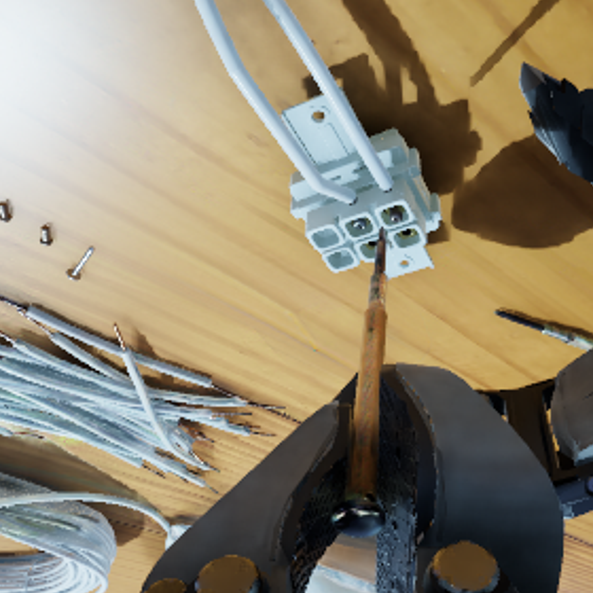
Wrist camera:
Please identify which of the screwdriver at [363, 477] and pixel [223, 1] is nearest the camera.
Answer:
the screwdriver at [363, 477]
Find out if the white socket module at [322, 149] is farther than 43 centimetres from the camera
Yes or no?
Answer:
no
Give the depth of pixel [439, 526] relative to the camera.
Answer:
approx. 8.1 centimetres
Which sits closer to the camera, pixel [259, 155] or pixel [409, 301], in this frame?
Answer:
pixel [259, 155]
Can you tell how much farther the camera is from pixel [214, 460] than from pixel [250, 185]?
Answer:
approx. 16.2 centimetres
